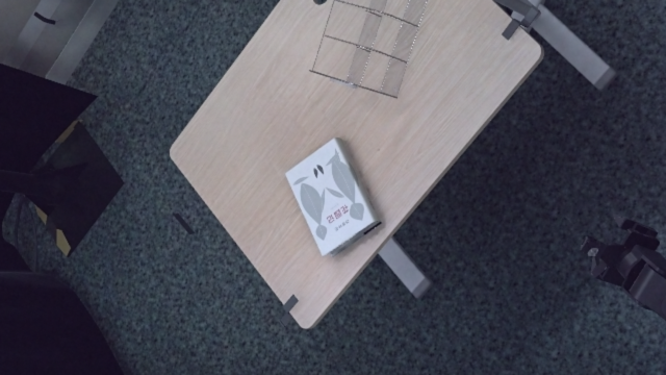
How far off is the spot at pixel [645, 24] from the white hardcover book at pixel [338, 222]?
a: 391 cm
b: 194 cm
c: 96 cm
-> c
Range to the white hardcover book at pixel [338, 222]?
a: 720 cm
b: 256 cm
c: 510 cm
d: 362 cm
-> b
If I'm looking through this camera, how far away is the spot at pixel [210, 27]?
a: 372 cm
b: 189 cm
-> a
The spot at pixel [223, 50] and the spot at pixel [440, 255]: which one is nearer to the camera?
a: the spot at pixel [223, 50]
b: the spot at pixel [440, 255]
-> b
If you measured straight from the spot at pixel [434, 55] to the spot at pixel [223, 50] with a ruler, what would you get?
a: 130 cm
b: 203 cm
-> a
